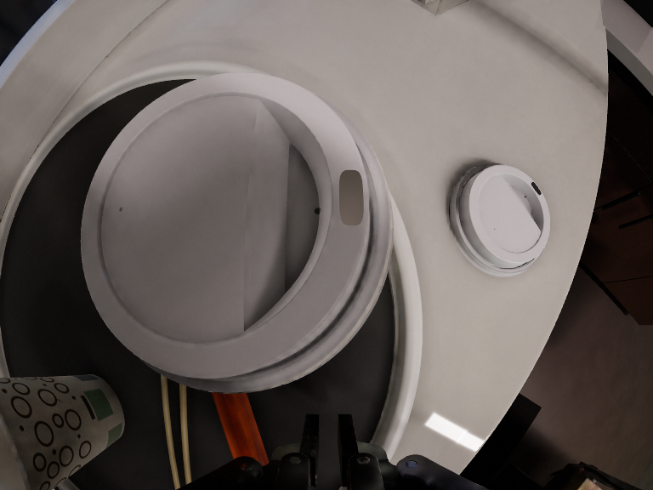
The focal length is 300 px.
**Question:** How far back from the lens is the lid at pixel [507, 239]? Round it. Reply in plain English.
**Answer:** I'd say 0.18 meters.

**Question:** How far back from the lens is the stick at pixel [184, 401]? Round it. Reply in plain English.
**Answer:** The depth is 0.16 meters.

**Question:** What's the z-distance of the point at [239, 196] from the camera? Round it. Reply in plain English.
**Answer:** Close to 0.06 meters.

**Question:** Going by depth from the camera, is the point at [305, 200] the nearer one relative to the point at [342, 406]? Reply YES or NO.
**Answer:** YES

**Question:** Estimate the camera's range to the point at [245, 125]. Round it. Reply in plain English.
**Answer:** About 0.06 meters.

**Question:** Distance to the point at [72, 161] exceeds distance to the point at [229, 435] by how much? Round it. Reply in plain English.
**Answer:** 0.05 meters farther.

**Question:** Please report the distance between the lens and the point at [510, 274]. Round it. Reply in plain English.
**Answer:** Looks like 0.19 meters.

